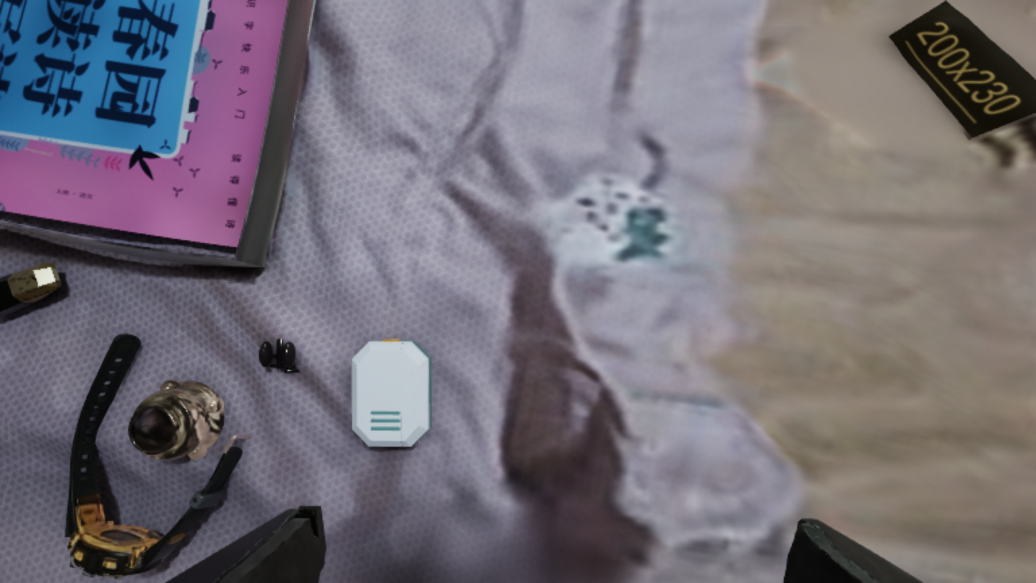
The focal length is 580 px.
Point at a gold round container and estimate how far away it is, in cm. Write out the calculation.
Pixel: (178, 412)
Opposite edges: (176, 380), (176, 458)
Span in pixels = 458 - 380 = 78 px
True span ≈ 4.8 cm
Depth = focal length × true span / span in pixels = 580 × 4.8 / 78 = 35.7 cm
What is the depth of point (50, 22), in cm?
36.9
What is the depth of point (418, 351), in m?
0.339
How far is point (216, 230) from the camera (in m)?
0.353
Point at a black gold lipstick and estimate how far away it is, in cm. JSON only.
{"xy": [10, 290], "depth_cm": 36.3}
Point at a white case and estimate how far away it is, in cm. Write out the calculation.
Pixel: (381, 396)
Opposite edges: (391, 340), (391, 446)
Span in pixels = 446 - 340 = 106 px
True span ≈ 6.1 cm
Depth = focal length × true span / span in pixels = 580 × 6.1 / 106 = 33.4 cm
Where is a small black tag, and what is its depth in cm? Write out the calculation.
Pixel: (957, 45)
Opposite edges: (923, 14), (1014, 121)
Span in pixels = √((1014 - 923)² + (121 - 14)²) = 140 px
True span ≈ 7.7 cm
Depth = focal length × true span / span in pixels = 580 × 7.7 / 140 = 31.9 cm
